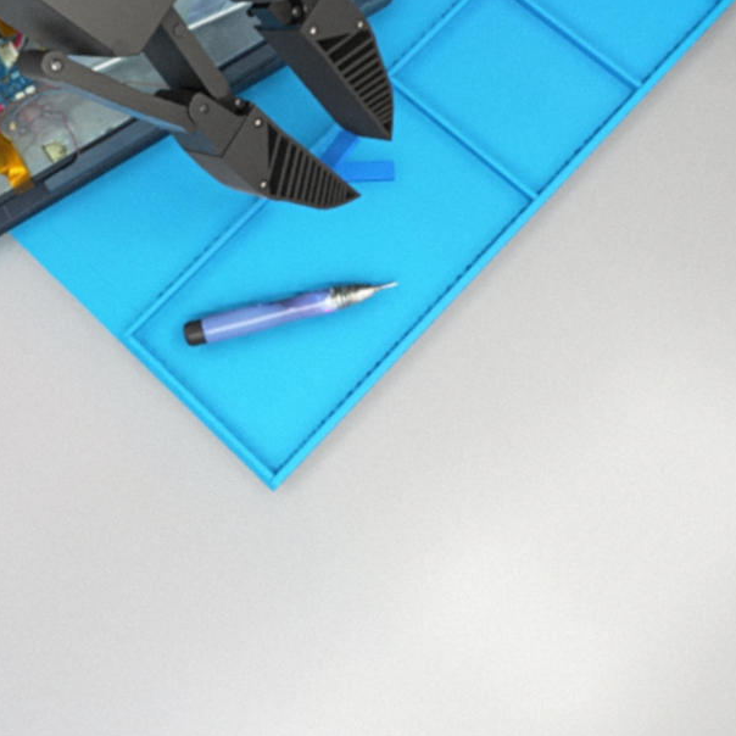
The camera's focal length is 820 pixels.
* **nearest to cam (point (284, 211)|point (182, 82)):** point (182, 82)
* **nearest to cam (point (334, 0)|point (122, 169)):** point (334, 0)
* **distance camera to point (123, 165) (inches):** 14.6
